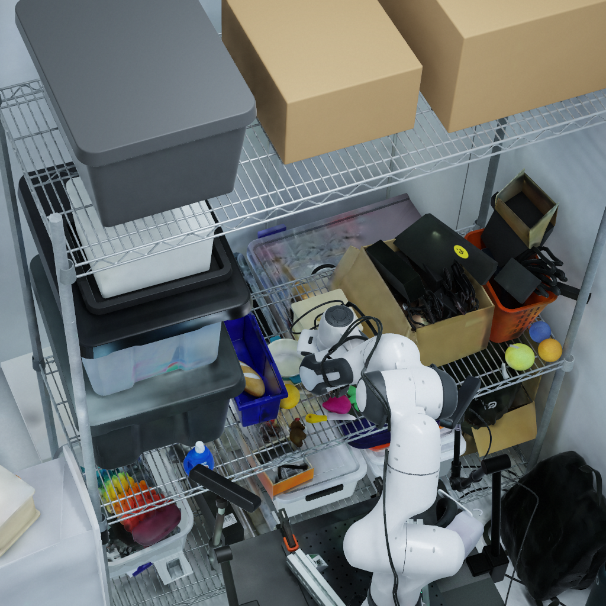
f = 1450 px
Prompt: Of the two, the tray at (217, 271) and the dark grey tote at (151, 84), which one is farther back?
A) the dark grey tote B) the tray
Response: B

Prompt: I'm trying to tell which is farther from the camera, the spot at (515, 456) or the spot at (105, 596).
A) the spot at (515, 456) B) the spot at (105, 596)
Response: A

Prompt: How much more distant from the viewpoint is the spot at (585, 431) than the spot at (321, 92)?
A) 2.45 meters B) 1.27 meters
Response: B

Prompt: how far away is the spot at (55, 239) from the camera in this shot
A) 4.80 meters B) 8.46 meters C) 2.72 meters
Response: C

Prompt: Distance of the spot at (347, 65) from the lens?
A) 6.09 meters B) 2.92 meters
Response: B

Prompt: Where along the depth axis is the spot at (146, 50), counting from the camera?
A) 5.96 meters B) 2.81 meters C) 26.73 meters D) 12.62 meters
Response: B

